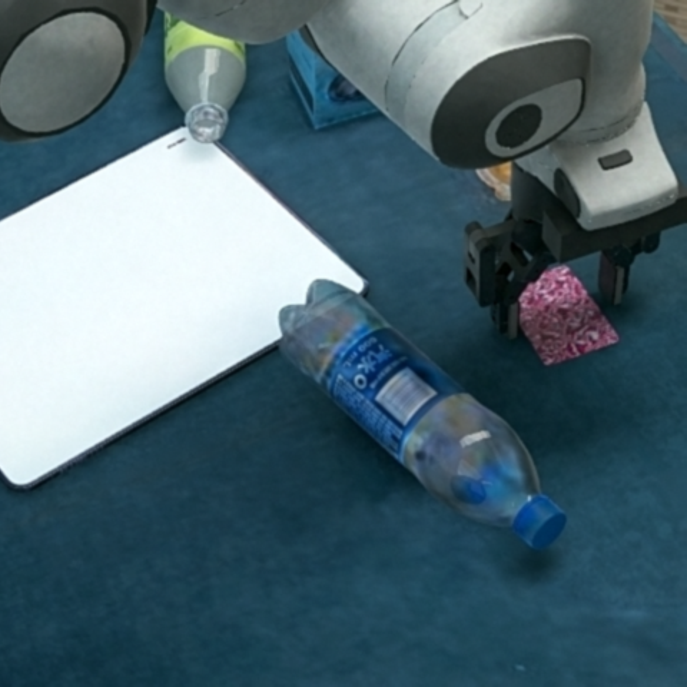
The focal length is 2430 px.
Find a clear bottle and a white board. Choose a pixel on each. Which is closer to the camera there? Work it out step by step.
Clear bottle: pixel (454, 448), depth ≈ 153.8 cm
White board: pixel (63, 282), depth ≈ 172.9 cm
Depths: 153.8 < 172.9
Closer to the camera: clear bottle
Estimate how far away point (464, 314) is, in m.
1.696
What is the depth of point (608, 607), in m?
1.524
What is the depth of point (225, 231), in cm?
175.5
